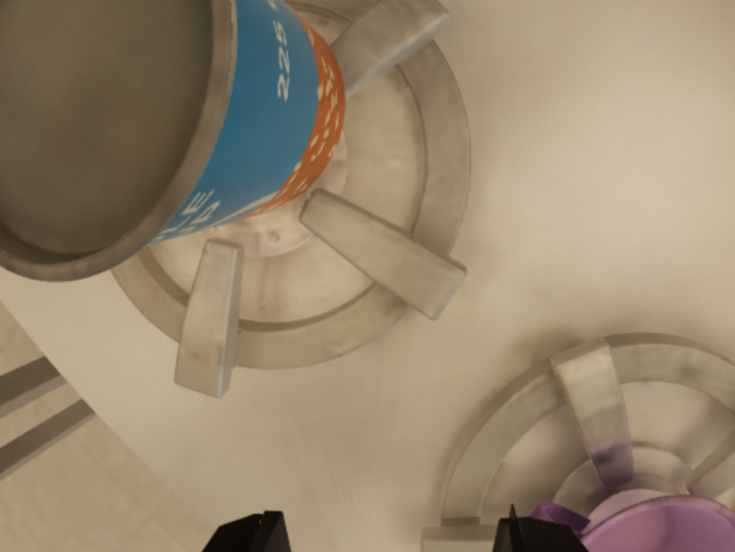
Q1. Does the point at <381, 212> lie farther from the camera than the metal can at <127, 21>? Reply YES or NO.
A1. YES

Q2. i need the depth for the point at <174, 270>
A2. 181 mm

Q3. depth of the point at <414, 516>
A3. 182 mm

